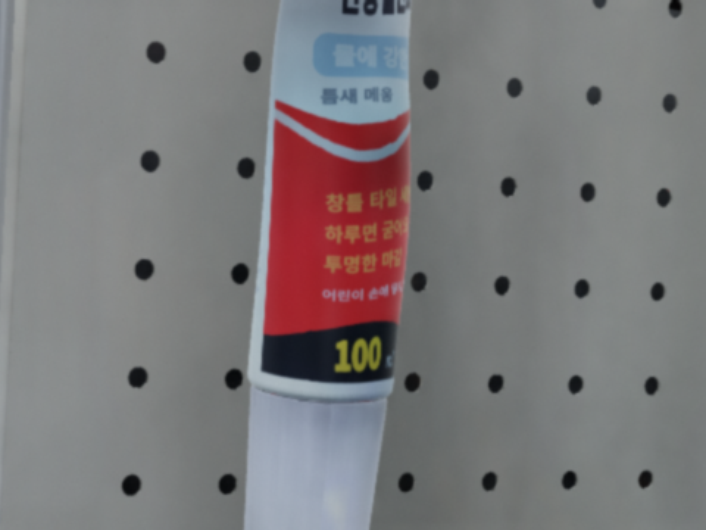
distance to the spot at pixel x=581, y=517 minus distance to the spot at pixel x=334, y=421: 15.9 centimetres.
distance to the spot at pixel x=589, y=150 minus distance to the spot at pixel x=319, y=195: 16.0 centimetres.
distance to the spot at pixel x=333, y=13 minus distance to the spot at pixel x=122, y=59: -8.5 centimetres.
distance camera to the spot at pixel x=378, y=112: 48.9 centimetres.
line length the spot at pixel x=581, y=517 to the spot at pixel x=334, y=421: 17.9 centimetres.
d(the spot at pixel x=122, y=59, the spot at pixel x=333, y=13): 10.2 centimetres.
